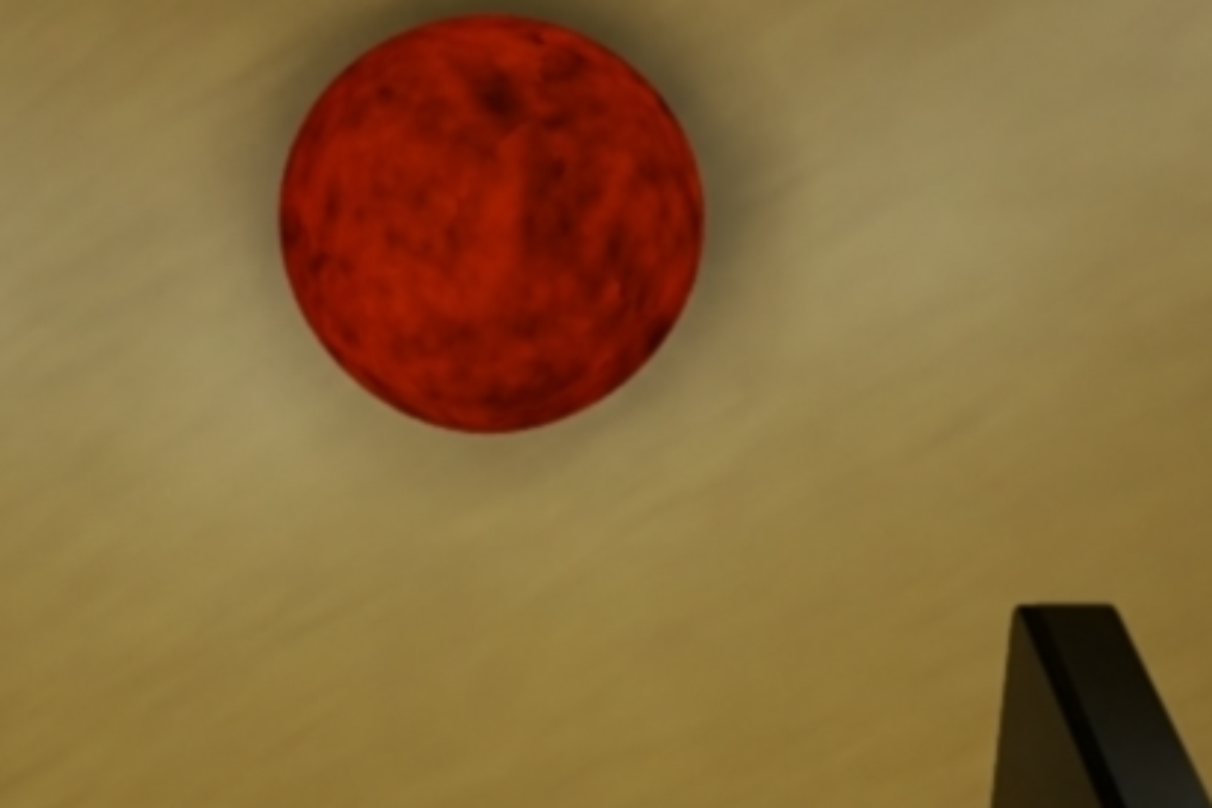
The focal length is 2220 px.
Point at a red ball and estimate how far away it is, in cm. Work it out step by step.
Position in the image: (508, 219)
Edge pixels: (342, 72), (639, 369)
Size in the image = sqrt((639 - 342)^2 + (369 - 72)^2) = 420 px
Actual size: about 4.2 cm
Distance = focal length * actual size / size in the image = 2220 * 4.2 / 420 = 22.2 cm
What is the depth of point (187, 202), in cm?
24.6
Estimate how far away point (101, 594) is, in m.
0.265
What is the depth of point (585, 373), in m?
0.216
